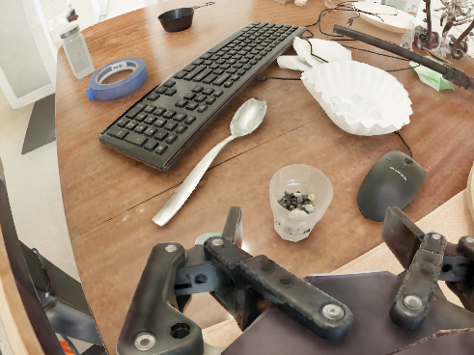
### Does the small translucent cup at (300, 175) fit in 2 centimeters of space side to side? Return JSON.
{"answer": false}

